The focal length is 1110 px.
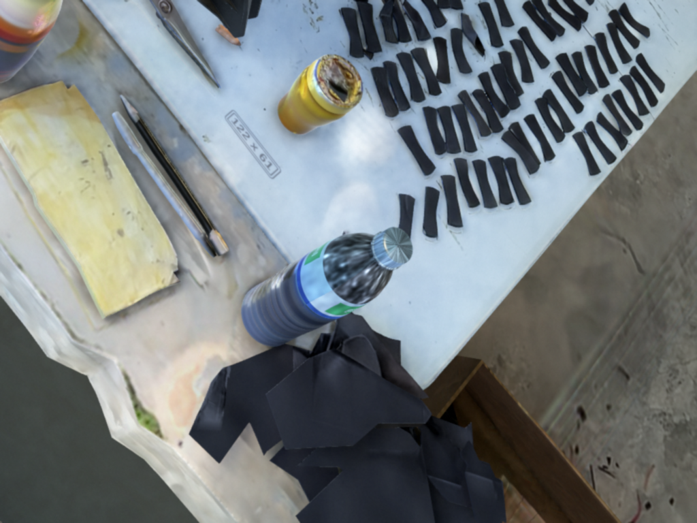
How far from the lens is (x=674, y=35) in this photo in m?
1.566

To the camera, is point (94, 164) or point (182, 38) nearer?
point (94, 164)

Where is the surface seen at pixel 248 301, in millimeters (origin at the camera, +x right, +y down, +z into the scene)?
(-90, 36, 1000)

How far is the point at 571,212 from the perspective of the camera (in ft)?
4.362

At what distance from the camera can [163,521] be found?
1.152 meters

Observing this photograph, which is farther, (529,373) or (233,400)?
(529,373)

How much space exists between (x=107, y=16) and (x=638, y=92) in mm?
754

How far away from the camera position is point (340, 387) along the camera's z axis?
1002 millimetres

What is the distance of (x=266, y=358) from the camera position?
1.009 m

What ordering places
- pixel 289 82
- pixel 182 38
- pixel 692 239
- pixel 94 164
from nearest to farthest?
pixel 94 164 → pixel 182 38 → pixel 289 82 → pixel 692 239

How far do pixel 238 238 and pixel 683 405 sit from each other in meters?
1.456

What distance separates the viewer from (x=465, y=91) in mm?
1292

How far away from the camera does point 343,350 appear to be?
102.3 centimetres

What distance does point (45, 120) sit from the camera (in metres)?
0.951

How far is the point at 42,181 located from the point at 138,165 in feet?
0.319

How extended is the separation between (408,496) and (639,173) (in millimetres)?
1489

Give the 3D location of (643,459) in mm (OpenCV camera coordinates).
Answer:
(567, 380, 2126)
